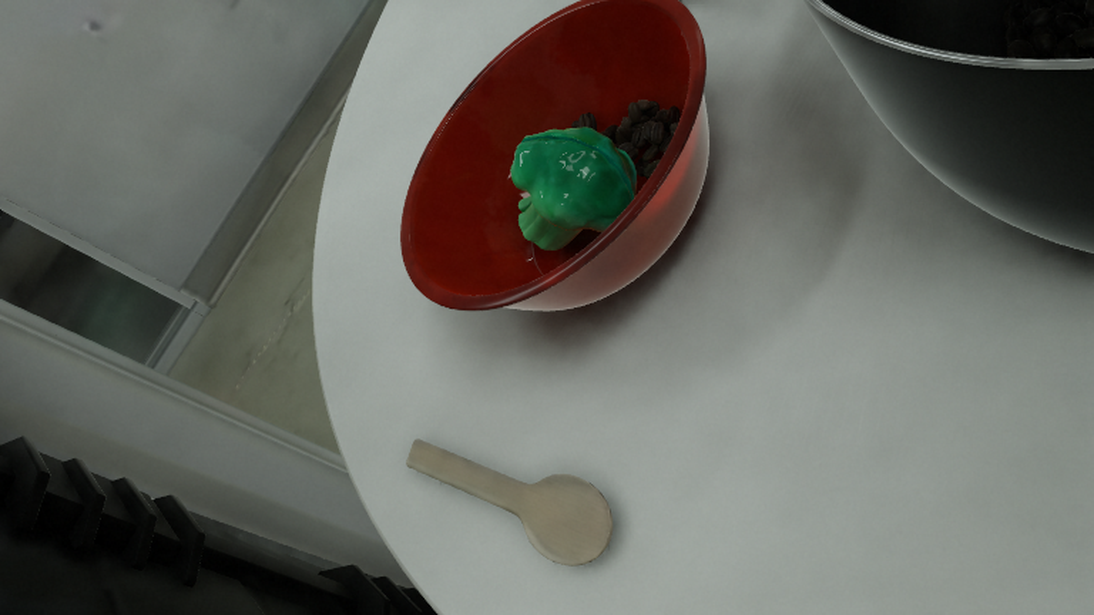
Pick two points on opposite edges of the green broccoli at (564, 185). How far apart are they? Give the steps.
Actual size ≈ 4.2 cm
Endpoints: (545, 138), (582, 229)
Size in pixels = sqrt((582 - 545)^2 + (229 - 138)^2) = 98 px
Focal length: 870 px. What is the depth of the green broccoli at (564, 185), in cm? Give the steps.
Distance from the camera = focal length * actual size / size in pixels = 870 * 4.2 / 98 = 37.3 cm
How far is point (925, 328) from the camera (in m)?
0.281
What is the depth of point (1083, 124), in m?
0.190
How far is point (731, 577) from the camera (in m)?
0.282
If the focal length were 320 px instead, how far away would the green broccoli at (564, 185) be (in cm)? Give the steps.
Distance from the camera = focal length * actual size / size in pixels = 320 * 4.2 / 98 = 13.7 cm
